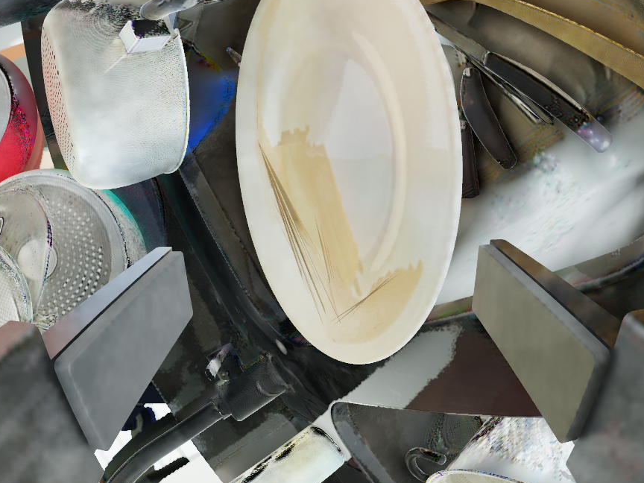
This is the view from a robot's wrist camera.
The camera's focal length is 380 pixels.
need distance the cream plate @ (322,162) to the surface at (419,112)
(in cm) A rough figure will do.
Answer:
Approximately 11 cm.
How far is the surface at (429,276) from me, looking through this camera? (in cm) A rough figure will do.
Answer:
15 cm.
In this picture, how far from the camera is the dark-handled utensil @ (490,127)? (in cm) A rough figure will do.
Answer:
Estimated at 25 cm.
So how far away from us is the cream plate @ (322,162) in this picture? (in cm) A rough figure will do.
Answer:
25 cm or so.
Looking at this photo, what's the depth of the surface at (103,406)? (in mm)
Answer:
Depth: 50 mm.
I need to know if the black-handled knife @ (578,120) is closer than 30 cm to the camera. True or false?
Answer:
True.
